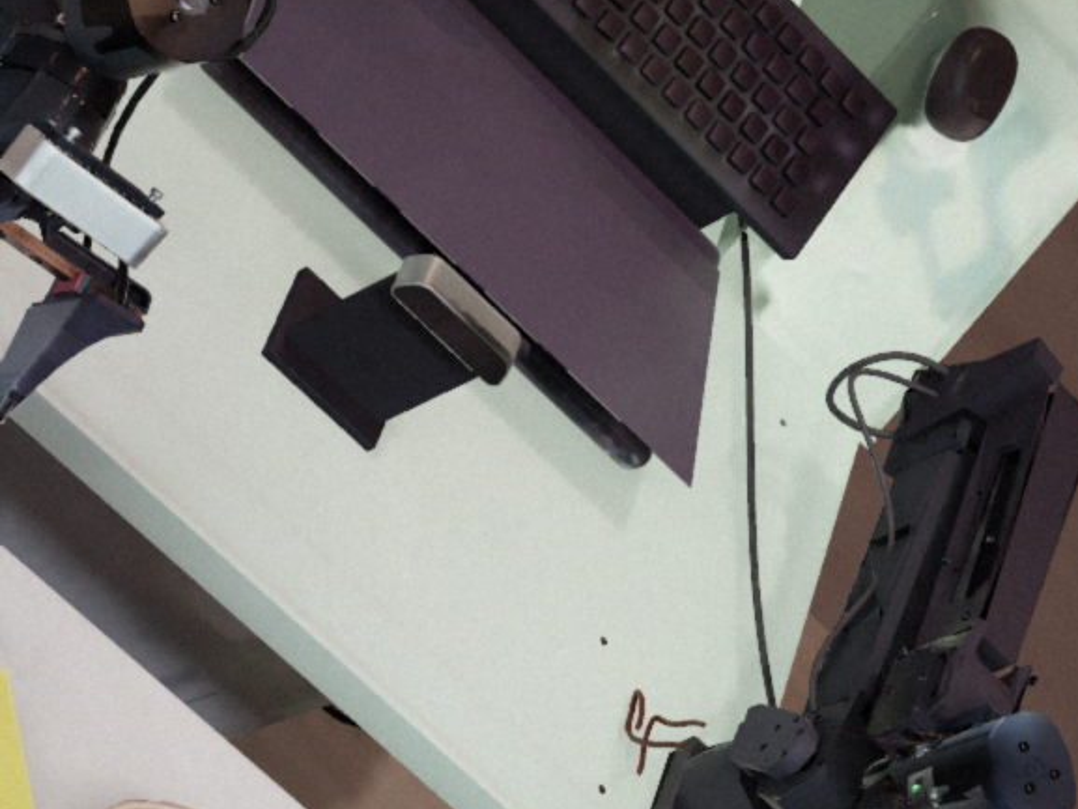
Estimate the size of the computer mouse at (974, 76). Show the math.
Real size: about 6.9 cm
Edge pixels: (945, 136), (997, 32)
Size in the image = sqrt((997 - 945)^2 + (136 - 32)^2) = 116 px
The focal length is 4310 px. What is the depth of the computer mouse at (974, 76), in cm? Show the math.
Distance = focal length * real size / size in the image = 4310 * 6.9 / 116 = 256.4 cm
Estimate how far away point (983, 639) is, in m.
2.232
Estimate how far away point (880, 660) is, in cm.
228.7
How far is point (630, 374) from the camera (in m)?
2.364
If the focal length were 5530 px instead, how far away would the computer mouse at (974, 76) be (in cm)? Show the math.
Distance = focal length * real size / size in the image = 5530 * 6.9 / 116 = 328.9 cm
